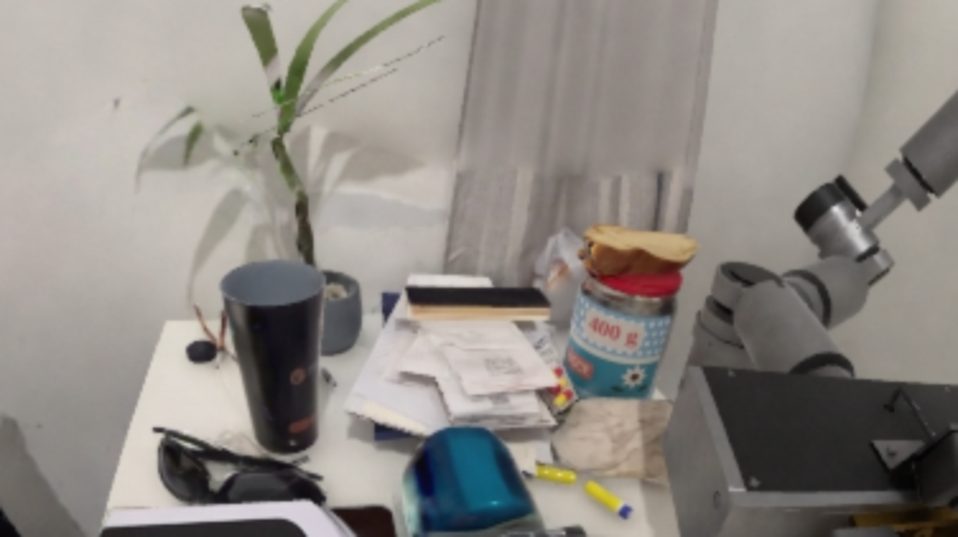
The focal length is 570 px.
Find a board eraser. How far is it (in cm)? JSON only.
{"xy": [523, 304], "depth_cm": 54.3}
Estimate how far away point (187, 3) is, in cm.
47.4
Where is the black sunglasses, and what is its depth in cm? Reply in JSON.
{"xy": [194, 489], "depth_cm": 34.6}
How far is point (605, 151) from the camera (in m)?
0.598
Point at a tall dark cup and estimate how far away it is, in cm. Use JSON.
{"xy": [278, 349], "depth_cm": 36.5}
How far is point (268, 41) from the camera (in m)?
0.371
